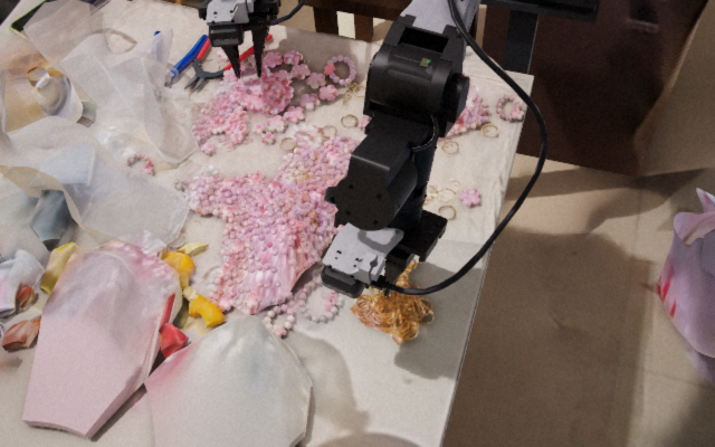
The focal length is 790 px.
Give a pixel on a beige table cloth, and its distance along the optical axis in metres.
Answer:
(226,158), 1.033 metres

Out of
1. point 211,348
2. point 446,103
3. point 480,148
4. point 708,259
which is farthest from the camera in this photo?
point 708,259

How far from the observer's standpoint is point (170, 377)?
0.837m

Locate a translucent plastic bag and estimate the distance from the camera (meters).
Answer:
[97,186], 0.970 meters

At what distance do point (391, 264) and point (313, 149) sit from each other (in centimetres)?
28.3

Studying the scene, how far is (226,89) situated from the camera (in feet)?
3.578

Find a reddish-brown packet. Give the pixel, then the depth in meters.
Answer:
[22, 335], 0.887 meters

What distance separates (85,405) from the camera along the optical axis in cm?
83.0

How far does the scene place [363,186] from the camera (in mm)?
669

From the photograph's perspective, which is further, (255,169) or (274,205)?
(255,169)

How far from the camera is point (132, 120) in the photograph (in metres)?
1.078

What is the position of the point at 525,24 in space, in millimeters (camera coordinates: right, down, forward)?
(259, -308, 1217)

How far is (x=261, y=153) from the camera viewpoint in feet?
3.394

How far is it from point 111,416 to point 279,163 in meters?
0.373

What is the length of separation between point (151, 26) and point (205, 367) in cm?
59.0

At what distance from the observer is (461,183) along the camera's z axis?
0.992m

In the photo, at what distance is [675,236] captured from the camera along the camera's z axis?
4.506 feet

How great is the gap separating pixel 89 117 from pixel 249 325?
0.441 meters

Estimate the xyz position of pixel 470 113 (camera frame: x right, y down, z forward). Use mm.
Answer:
(151, -146, 1049)

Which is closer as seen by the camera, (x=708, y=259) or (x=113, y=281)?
(x=113, y=281)
